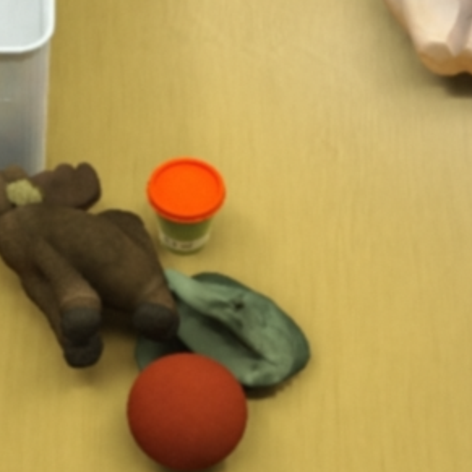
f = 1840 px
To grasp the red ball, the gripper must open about 7.9 cm.
